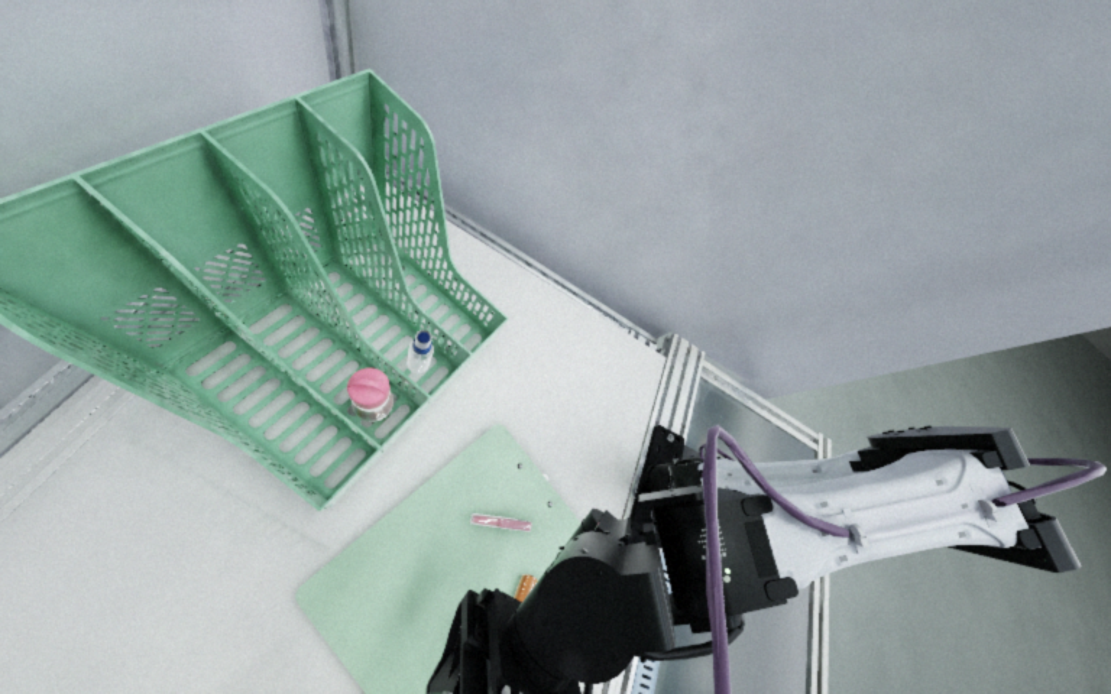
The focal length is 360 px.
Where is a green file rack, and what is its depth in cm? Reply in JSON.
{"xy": [128, 208], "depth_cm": 27.5}
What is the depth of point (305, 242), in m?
0.316
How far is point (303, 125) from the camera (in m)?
0.338
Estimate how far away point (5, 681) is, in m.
0.326
